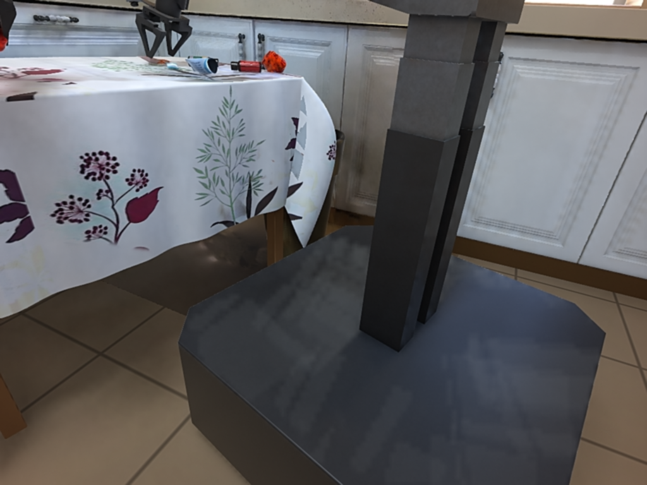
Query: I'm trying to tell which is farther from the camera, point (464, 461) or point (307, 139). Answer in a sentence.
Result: Point (307, 139), it's more distant.
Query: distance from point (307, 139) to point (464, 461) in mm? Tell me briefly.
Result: Estimated: 748 millimetres.
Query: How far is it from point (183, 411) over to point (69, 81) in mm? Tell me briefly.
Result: Approximately 655 millimetres.
